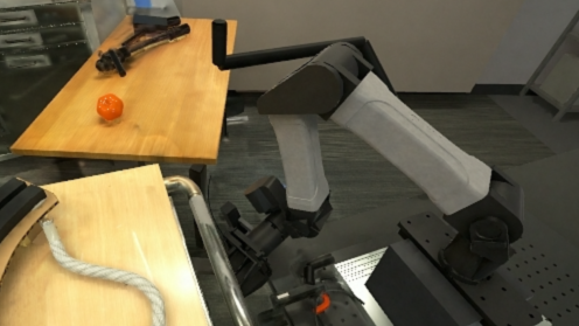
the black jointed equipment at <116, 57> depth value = 119.2 centimetres
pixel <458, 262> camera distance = 49.2 centimetres
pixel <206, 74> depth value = 134.5 centimetres
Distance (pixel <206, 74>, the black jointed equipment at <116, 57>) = 35.1 centimetres
